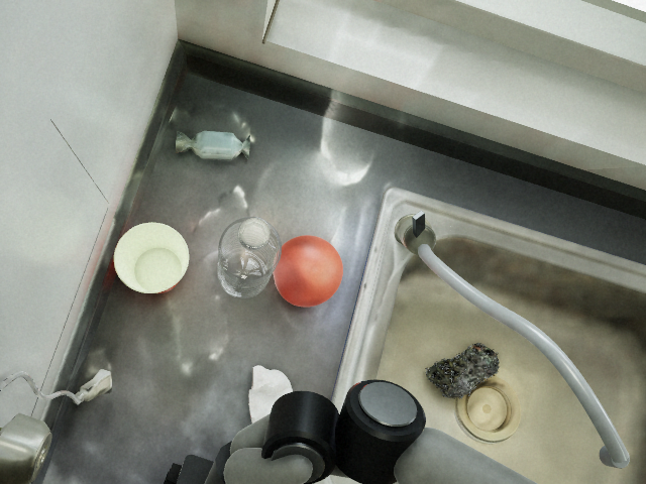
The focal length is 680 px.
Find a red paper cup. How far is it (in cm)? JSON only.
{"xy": [162, 260], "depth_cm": 78.3}
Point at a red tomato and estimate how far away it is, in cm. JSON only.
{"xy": [300, 285], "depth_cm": 74.7}
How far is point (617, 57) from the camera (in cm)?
75.6
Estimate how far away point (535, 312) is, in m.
1.009
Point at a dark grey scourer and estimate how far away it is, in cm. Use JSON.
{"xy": [451, 373], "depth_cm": 94.8}
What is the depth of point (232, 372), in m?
0.776
